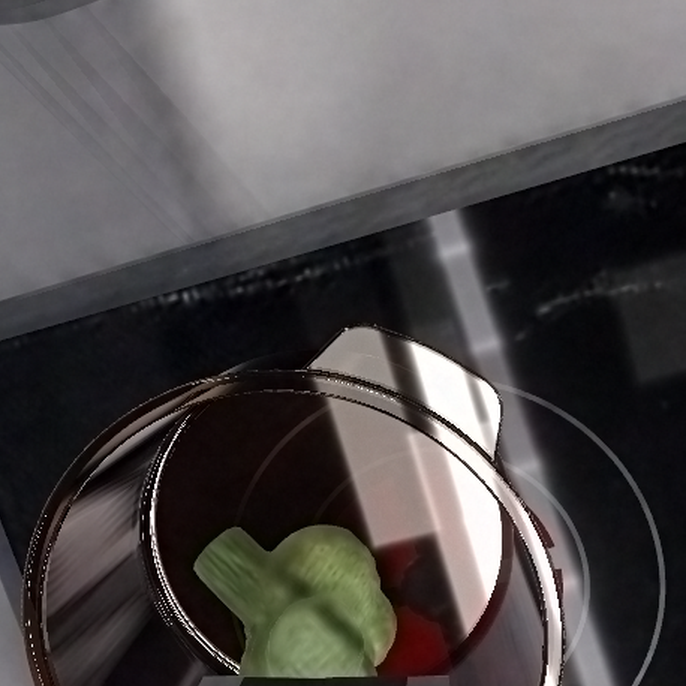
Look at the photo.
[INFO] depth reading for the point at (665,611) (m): 0.16
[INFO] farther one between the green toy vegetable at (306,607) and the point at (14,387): point at (14,387)
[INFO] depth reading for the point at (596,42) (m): 0.15
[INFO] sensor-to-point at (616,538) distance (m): 0.16
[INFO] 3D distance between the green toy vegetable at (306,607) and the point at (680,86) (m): 0.12
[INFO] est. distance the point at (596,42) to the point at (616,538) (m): 0.10
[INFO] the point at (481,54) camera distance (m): 0.15
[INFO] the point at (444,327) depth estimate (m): 0.16
